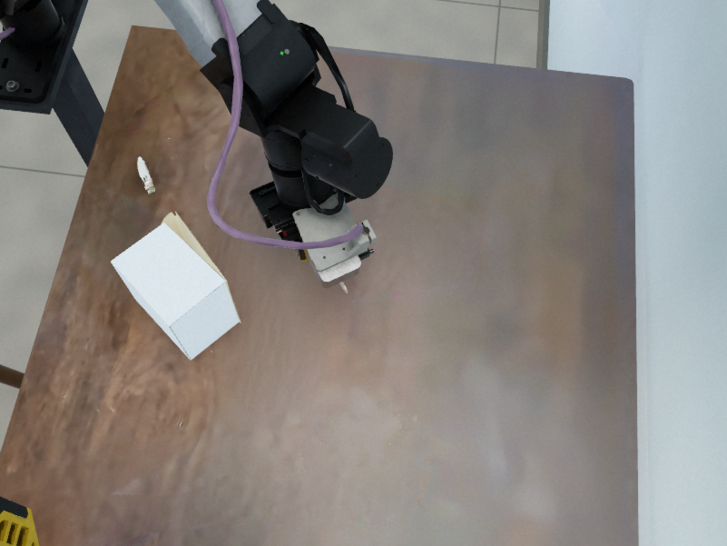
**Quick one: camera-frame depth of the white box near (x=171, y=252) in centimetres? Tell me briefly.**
79.4 centimetres from the camera.

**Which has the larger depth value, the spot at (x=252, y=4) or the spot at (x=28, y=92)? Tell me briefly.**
The more distant is the spot at (x=28, y=92).

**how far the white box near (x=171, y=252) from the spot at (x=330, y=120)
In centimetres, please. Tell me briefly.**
About 21.3 centimetres, straight-line.

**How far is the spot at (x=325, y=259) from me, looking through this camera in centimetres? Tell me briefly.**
77.3 centimetres, roughly.

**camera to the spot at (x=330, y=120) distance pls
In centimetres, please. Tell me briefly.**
The depth is 69.6 centimetres.

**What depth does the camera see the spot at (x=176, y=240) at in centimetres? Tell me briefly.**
79.9 centimetres.

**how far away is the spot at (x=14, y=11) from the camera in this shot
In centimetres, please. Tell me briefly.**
About 91.2 centimetres from the camera.

